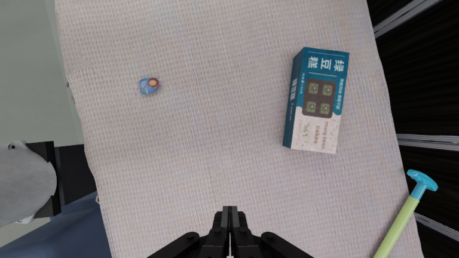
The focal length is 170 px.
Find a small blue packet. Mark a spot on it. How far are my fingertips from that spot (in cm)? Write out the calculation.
Where the fingertips would meet: pixel (230, 219), depth ~ 15.5 cm
Small blue packet: pixel (153, 86), depth ~ 37.7 cm
Forward = object depth - fingertip depth = 37.7 - 15.5 = 22.2 cm
Right of the fingertips ~ -17.3 cm
Down from the fingertips ~ -18.1 cm
Total distance = sqrt(forward**2 + right**2 + down**2) = sqrt(22.2**2 + (-17.3)**2 + (-18.1)**2) = 33.5 cm
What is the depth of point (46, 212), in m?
0.373
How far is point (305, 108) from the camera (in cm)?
33.6
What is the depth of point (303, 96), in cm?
33.6
